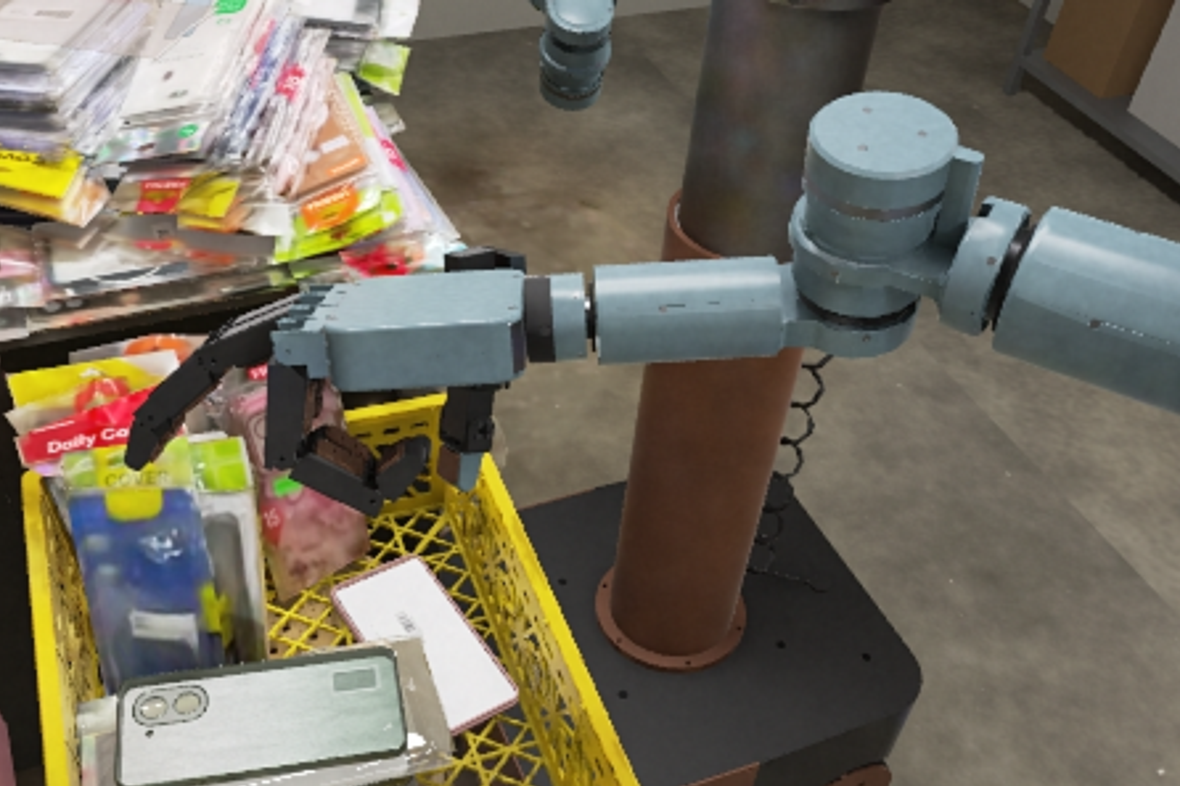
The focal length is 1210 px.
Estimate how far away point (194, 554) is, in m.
0.801
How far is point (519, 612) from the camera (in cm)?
88.8
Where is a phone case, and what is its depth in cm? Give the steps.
Pixel: (276, 699)
Opposite edges: (116, 739), (401, 698)
Size in the image = sqrt((401 - 116)^2 + (739 - 698)^2) = 288 px
True size: about 17.3 cm
Depth = focal length * true size / size in the image = 1210 * 17.3 / 288 = 72.7 cm
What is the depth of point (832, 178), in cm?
50.8
